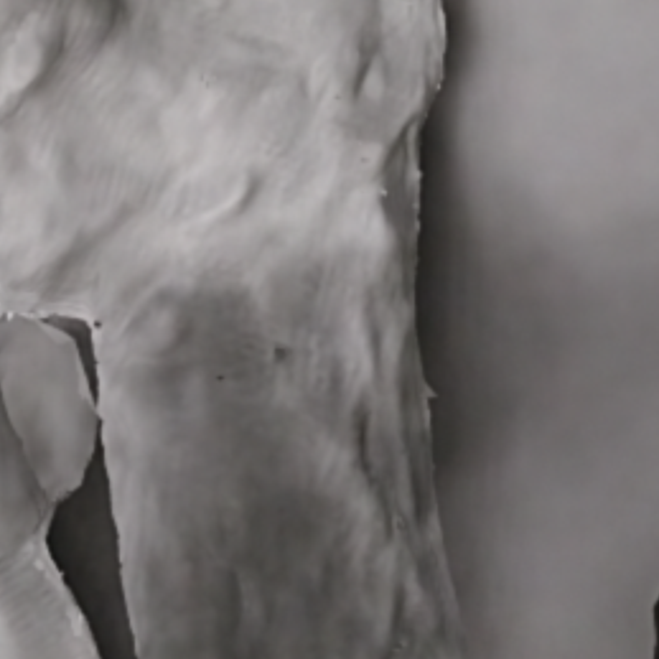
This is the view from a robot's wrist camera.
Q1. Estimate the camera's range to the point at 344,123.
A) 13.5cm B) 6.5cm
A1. A

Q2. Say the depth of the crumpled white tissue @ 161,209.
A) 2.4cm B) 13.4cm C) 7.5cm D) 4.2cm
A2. B

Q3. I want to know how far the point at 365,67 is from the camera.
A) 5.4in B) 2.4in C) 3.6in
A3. A

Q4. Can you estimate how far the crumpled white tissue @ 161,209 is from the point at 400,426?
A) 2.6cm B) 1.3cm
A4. A

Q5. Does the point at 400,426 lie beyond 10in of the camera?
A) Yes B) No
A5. B

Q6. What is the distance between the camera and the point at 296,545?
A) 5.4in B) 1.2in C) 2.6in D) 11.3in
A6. A

